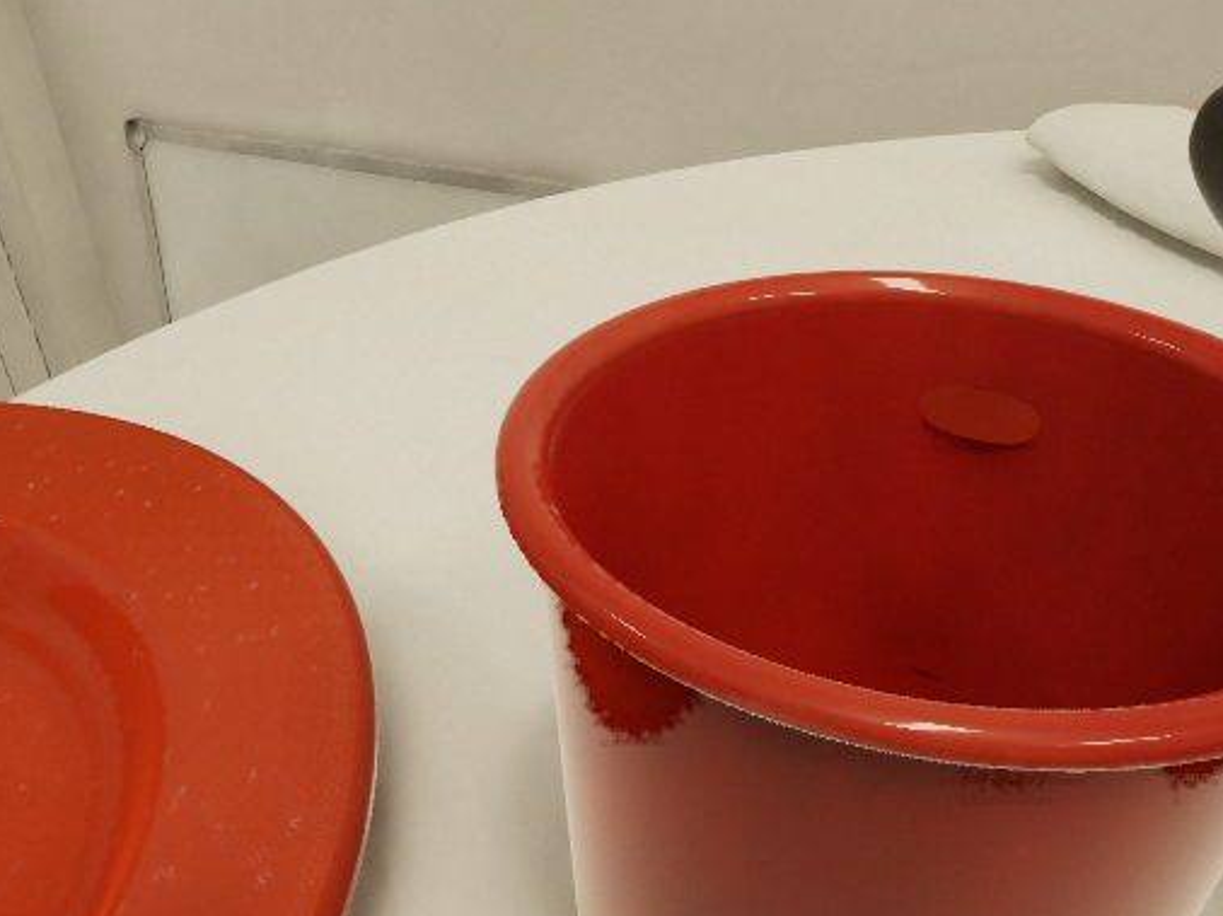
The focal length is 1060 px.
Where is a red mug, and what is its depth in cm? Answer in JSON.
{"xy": [820, 595], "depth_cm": 17.6}
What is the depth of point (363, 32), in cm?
97.1
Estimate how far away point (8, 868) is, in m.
0.168
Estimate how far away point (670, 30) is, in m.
0.836
